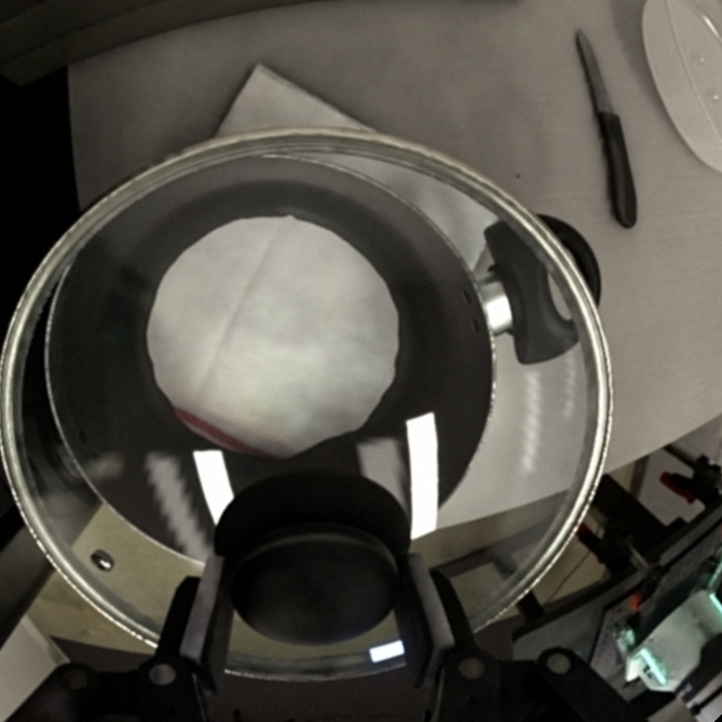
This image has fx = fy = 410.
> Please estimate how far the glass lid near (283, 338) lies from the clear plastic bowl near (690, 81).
0.414 meters.
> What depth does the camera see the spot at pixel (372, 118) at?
0.262 meters.
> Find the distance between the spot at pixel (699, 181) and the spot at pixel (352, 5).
0.404 meters.
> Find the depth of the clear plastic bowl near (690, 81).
0.222 meters.
